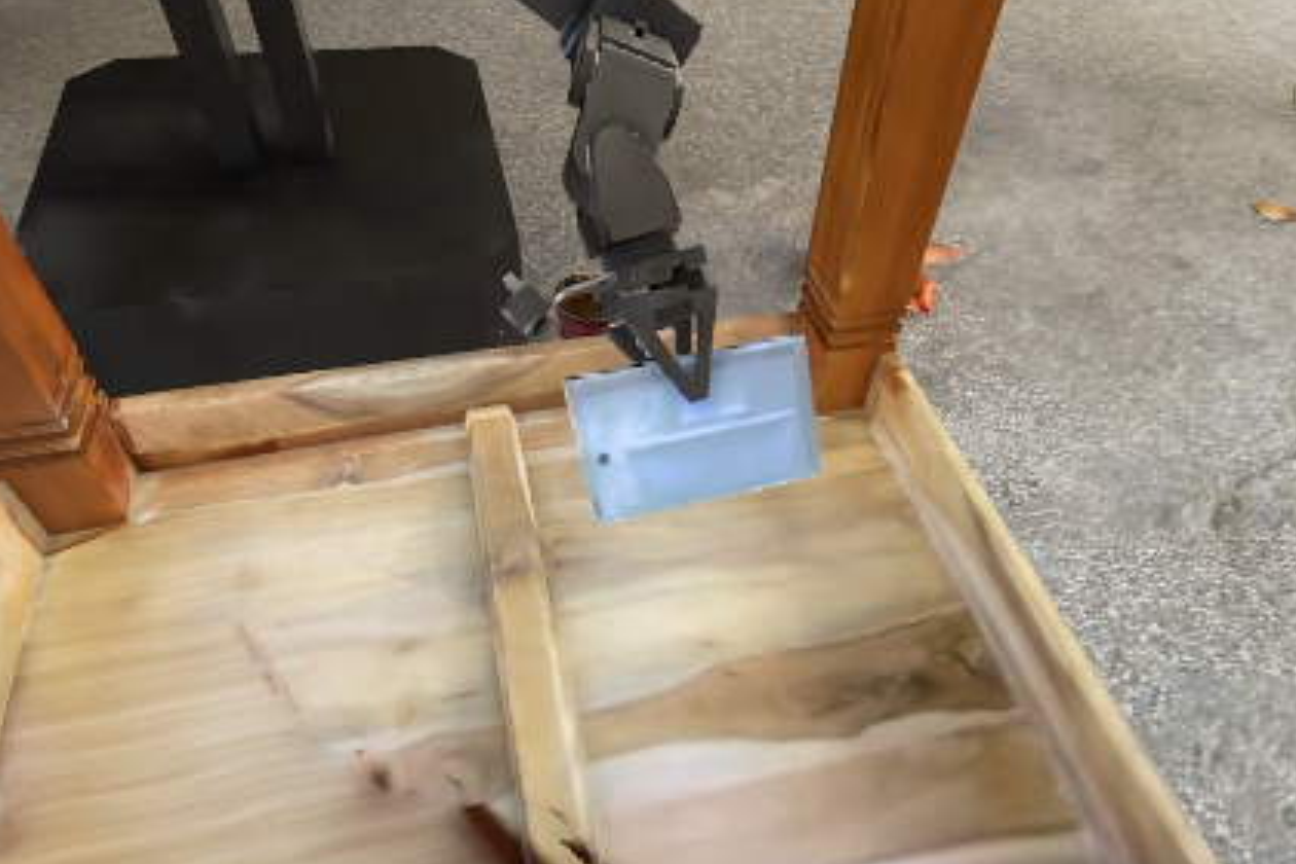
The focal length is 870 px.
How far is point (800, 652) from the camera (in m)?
0.660
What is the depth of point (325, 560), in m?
0.678
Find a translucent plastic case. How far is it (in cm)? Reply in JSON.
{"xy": [702, 448], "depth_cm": 62.9}
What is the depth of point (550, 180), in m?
1.700
